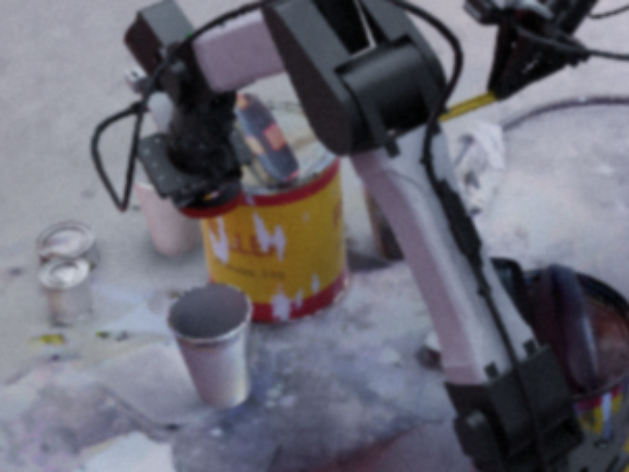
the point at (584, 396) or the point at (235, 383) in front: point at (584, 396)
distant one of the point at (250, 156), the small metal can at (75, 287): small metal can at (75, 287)
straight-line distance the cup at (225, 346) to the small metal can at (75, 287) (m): 0.26
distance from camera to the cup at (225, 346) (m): 1.51
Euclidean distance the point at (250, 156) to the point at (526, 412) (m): 0.46
